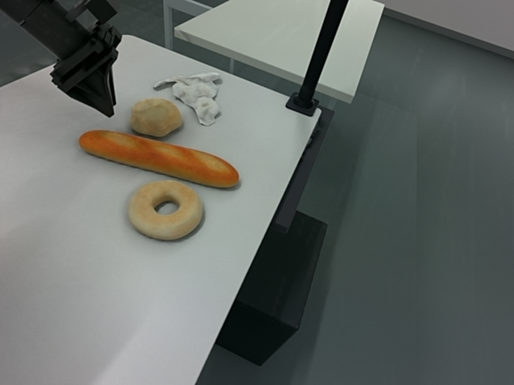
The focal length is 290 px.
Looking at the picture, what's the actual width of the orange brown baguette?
2.1 inches.
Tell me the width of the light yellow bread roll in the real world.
3.8 inches.
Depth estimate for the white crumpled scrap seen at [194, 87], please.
26.7 inches.
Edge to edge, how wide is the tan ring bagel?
4.3 inches.
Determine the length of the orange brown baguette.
11.0 inches.
